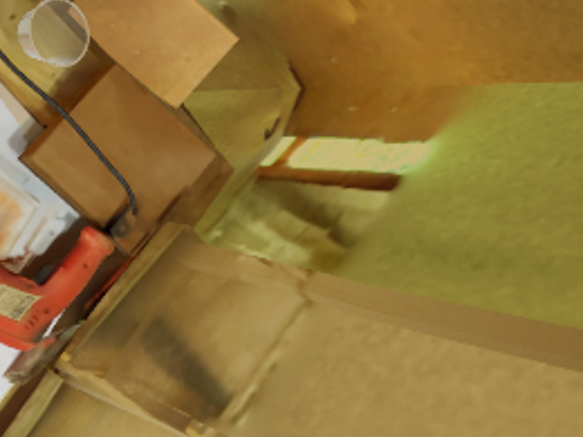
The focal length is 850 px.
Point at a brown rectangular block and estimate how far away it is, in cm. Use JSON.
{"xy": [122, 137], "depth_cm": 109.5}
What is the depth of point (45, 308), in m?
1.05
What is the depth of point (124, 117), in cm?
109.3
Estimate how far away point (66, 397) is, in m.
1.10
